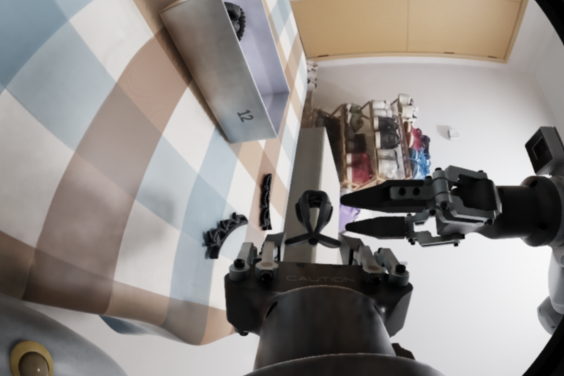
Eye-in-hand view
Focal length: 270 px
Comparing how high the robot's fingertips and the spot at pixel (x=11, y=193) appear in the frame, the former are lower.
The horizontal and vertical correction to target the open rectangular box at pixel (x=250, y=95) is 62 millimeters to the left and 135 millimeters up.
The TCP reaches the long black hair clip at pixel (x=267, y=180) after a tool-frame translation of 66 millimeters to the left, 32 millimeters up and 197 millimeters forward.
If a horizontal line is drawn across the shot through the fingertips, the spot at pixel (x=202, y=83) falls above it.
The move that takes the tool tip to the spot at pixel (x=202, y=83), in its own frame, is 114 millimeters to the left, 152 millimeters up and 36 millimeters forward.
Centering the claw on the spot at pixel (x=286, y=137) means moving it 44 millimeters to the left and 110 millimeters up.
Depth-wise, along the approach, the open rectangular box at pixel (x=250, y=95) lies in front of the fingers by 45 millimeters.
